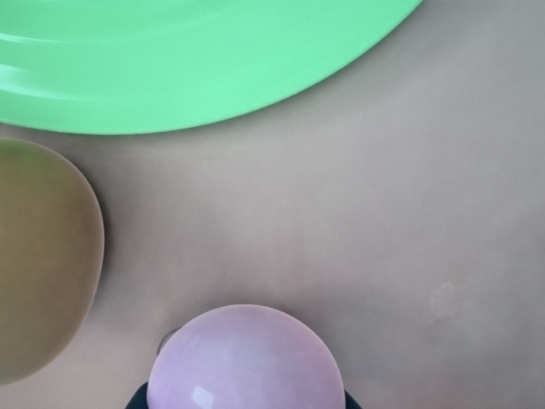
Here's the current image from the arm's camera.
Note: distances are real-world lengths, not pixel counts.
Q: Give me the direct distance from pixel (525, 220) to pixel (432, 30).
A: 0.059m
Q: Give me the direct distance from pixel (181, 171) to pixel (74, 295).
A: 0.048m
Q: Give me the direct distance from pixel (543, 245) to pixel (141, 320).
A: 0.138m
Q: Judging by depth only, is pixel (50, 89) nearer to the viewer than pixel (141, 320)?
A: yes
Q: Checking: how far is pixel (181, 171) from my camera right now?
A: 0.148m
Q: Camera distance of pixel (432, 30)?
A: 0.118m
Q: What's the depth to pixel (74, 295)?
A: 0.131m
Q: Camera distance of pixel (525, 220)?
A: 0.133m
